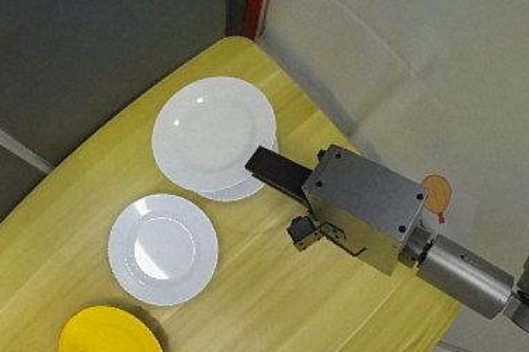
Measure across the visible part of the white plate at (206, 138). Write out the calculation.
Real size ≈ 14.3 cm
Opposite edges: (176, 183), (249, 83)
Size in pixels = √((249 − 176)² + (183 − 83)²) = 124 px
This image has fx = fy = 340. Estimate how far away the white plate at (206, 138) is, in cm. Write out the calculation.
Depth = focal length × real size / size in pixels = 340 × 14.3 / 124 = 39.2 cm
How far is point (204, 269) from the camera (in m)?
0.422
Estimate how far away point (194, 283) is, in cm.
41.7
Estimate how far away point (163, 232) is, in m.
0.426
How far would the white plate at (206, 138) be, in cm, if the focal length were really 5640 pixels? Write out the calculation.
Depth = focal length × real size / size in pixels = 5640 × 14.3 / 124 = 650.4 cm
